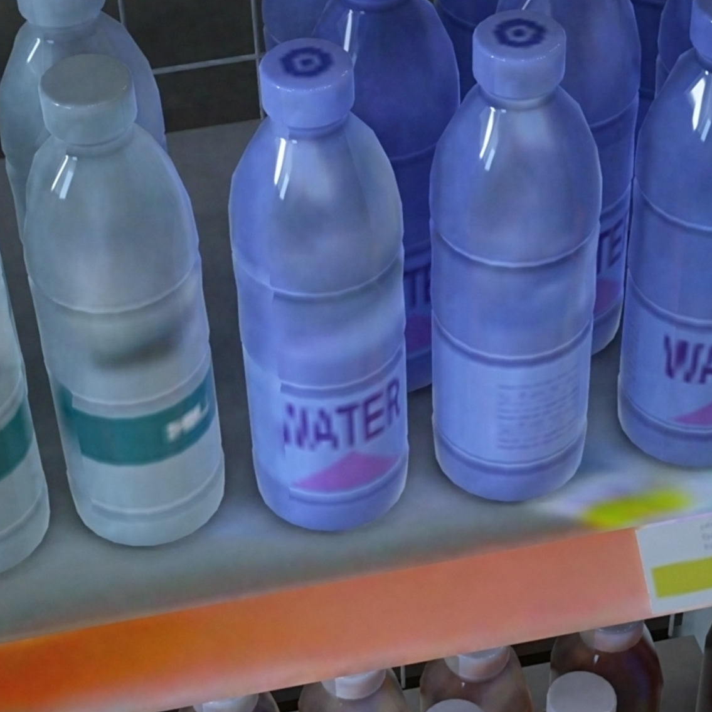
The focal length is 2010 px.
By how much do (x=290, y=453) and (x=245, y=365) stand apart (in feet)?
0.123

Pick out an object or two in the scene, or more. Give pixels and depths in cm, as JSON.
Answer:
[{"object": "large water bottle", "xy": [522, 434], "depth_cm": 76.1}, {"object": "clear bottle", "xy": [120, 284], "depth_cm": 68.5}]

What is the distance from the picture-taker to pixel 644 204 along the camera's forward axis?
730 mm

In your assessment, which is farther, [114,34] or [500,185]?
[114,34]

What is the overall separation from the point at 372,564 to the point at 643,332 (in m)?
0.137

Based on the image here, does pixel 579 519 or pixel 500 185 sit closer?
pixel 500 185

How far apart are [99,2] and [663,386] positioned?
0.846ft

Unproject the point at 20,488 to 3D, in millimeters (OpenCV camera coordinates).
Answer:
(-126, 50, 753)

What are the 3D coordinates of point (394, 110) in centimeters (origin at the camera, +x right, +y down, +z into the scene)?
(1.4, -9.0, 73.5)

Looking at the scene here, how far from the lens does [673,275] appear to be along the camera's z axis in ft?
2.410

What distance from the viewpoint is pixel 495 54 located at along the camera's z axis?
0.663 metres

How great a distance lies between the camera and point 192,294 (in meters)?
0.711

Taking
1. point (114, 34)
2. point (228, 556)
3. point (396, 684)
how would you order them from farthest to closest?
point (396, 684) → point (228, 556) → point (114, 34)

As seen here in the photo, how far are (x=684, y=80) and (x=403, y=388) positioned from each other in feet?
0.514

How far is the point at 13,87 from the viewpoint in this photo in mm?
729

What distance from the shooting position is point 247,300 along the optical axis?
0.714 m

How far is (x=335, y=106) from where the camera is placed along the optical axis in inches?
26.02

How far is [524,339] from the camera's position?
72.7 centimetres
